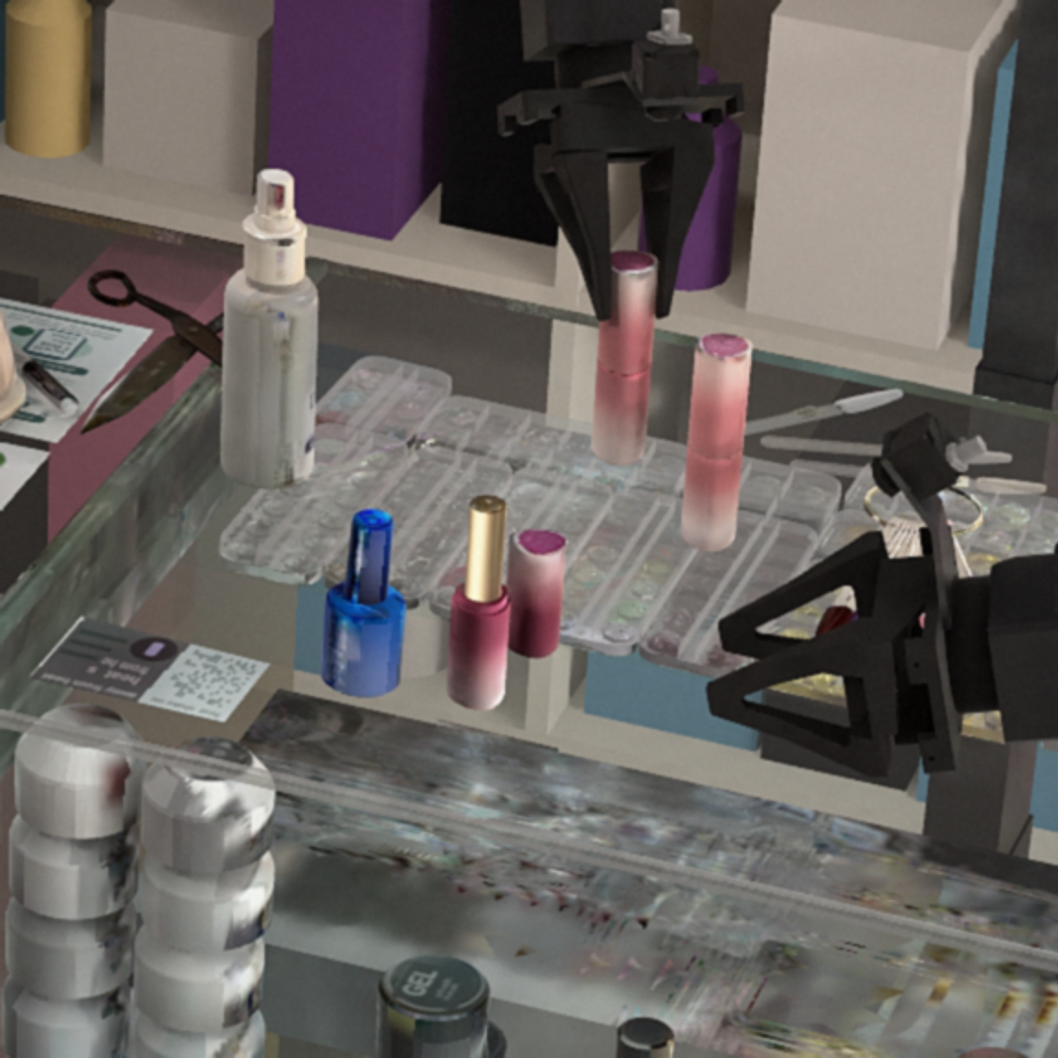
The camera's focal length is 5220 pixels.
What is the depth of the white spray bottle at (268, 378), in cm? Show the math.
Real span ≈ 4.2 cm
Edges: (222, 378), (315, 380)
Apparent span = √((315 - 222)² + (380 - 378)²) = 93 px
Distance from the camera = focal length × real span / apparent span = 5220 × 4.2 / 93 = 235.7 cm
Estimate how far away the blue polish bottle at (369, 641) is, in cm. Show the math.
Real span ≈ 3.3 cm
Edges: (323, 637), (401, 644)
Apparent span = √((401 - 323)² + (644 - 637)²) = 78 px
Distance from the camera = focal length × real span / apparent span = 5220 × 3.3 / 78 = 220.8 cm
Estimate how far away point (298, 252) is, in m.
2.320
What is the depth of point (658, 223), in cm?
237.3
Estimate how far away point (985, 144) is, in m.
3.869
